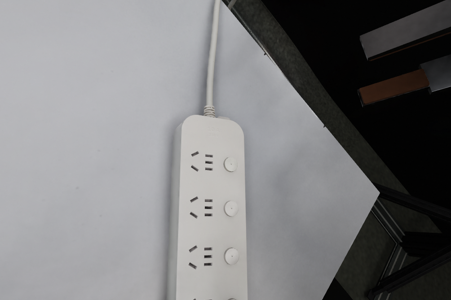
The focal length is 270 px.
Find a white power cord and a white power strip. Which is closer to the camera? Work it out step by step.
White power cord: pixel (213, 32), depth ≈ 30.9 cm
White power strip: pixel (209, 238), depth ≈ 24.1 cm
Comparison: 24.1 < 30.9
Answer: white power strip
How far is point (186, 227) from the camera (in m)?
0.236
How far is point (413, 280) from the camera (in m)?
1.069
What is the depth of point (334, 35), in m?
1.168
